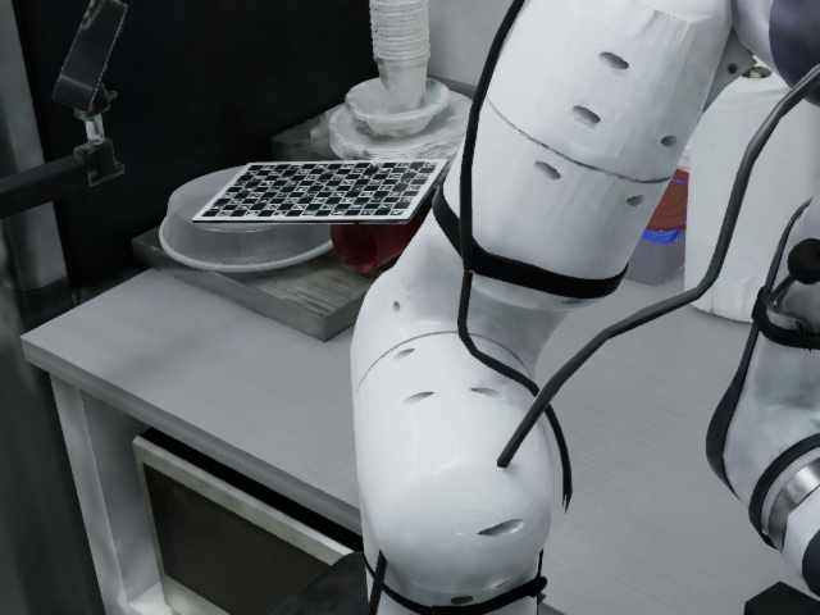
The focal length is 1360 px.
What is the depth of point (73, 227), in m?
1.816
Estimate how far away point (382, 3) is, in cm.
194.4
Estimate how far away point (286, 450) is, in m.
1.498
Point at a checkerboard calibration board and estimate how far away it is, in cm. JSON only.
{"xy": [359, 183], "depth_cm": 182.1}
